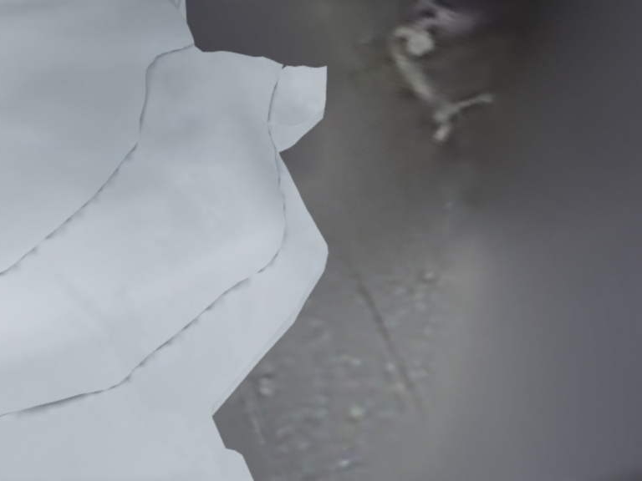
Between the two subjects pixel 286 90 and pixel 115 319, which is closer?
pixel 115 319

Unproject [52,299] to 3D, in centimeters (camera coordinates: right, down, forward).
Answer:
(-16.0, 3.5, 58.9)

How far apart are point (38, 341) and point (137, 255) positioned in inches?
3.09

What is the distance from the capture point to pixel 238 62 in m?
0.680

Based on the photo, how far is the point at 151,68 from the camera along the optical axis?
648 mm

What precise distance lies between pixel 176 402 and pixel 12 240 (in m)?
0.144

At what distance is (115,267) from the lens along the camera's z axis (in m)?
0.607

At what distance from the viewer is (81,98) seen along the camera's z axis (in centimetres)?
61.2

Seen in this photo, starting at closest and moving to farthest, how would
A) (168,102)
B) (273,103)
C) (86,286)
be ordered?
(86,286)
(168,102)
(273,103)

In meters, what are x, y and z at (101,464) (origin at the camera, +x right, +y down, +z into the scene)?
(-0.136, 0.139, 0.614)

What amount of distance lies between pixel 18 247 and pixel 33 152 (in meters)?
0.058

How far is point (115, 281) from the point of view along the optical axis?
1.993 feet

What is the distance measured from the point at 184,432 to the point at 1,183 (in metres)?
0.191

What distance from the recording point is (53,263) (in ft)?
1.934

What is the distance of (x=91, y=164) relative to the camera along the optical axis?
604mm

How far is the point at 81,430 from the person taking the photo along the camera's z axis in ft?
1.997

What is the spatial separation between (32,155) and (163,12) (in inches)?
5.51

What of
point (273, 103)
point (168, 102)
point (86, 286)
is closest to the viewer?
point (86, 286)

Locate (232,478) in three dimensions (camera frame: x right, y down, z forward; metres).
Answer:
(-0.057, 0.153, 0.639)

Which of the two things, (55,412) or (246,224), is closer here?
(55,412)

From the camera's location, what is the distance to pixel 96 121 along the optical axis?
2.004ft

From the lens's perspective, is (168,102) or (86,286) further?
(168,102)

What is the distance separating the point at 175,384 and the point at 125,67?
0.206 meters
